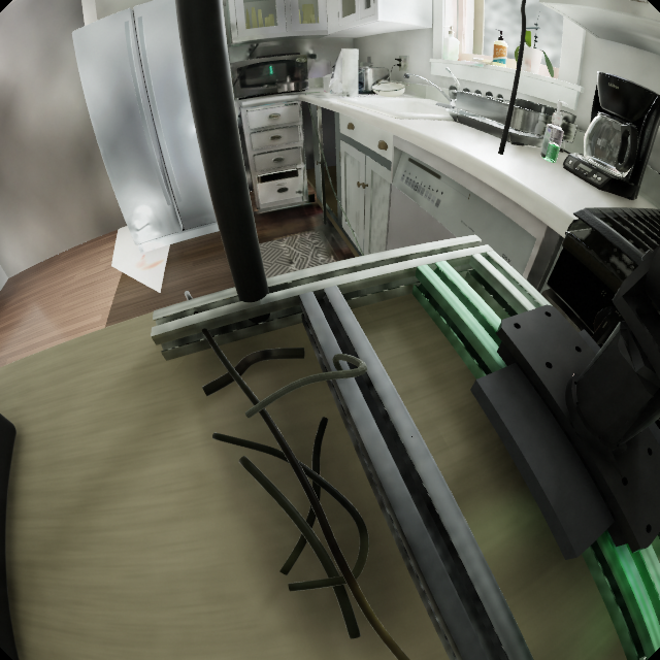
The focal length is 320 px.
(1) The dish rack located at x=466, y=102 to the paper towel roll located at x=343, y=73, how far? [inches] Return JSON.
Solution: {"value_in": 35}
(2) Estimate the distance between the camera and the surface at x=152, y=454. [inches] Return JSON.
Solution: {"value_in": 9}
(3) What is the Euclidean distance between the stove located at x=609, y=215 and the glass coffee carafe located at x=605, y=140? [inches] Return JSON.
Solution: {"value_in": 14}
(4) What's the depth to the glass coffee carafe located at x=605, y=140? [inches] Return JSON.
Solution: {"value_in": 18}
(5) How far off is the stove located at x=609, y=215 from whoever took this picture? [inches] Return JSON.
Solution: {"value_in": 13}
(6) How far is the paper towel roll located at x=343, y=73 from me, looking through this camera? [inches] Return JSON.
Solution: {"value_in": 51}
